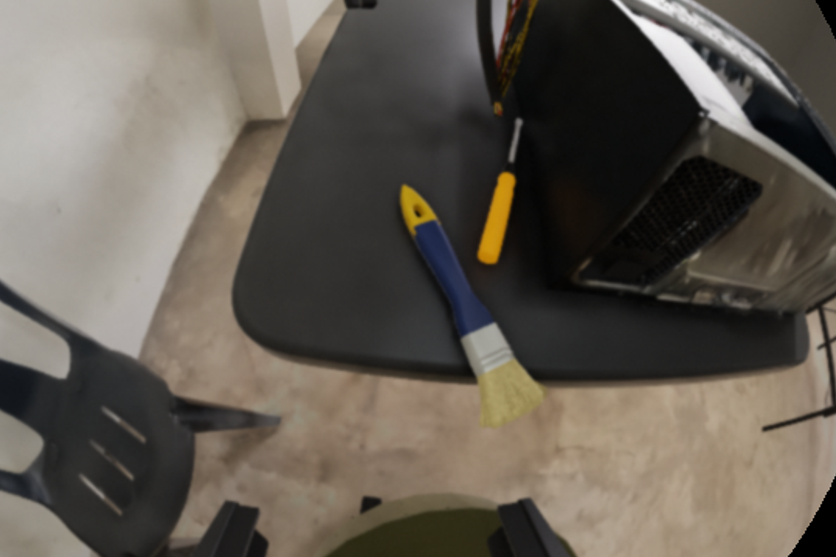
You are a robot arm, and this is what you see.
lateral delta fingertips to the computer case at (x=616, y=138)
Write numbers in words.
right by one hundred thirty-three millimetres

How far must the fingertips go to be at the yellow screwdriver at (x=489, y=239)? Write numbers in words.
one hundred ninety millimetres

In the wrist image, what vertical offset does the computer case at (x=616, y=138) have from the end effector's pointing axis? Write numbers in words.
up by one hundred forty-nine millimetres

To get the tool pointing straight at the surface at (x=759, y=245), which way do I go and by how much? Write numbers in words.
right by two hundred sixty-seven millimetres, up by ninety-four millimetres

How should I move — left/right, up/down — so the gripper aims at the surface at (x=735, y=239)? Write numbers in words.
right by two hundred thirty-five millimetres, up by ninety-seven millimetres

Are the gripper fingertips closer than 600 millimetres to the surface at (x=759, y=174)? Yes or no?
yes

